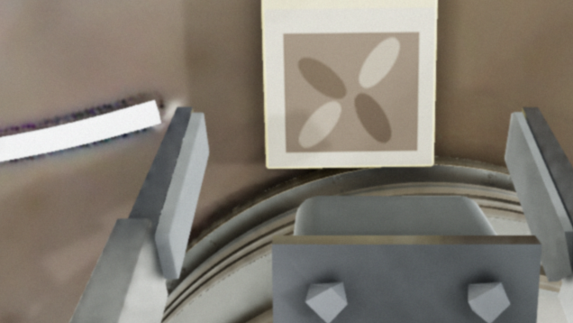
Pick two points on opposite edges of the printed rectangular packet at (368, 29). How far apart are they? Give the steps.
Actual size ≈ 5.7 cm
Opposite edges: (262, 30), (436, 29)
Apparent size = √((436 - 262)² + (30 - 29)²) = 174 px
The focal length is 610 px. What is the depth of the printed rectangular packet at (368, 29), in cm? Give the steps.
Depth = focal length · actual size / apparent size = 610 · 5.7 / 174 = 20.0 cm
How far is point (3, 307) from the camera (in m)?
0.237
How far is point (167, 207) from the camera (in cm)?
13.0
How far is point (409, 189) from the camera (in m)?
0.211
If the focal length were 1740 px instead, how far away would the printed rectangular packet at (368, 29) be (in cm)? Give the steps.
Depth = focal length · actual size / apparent size = 1740 · 5.7 / 174 = 57.0 cm
